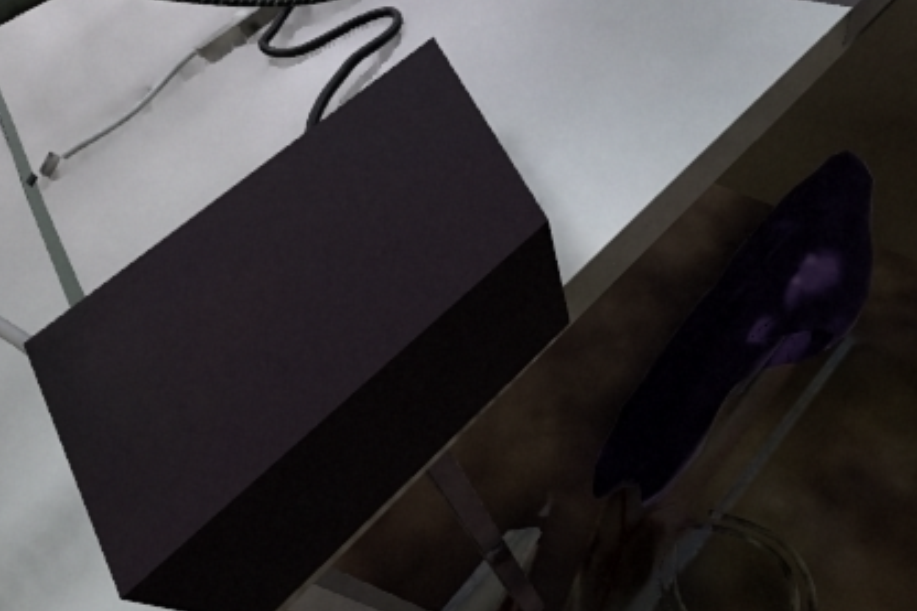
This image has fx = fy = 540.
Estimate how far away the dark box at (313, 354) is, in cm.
12.9
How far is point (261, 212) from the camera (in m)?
0.18
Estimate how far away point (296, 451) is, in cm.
12.1
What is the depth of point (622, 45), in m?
0.27
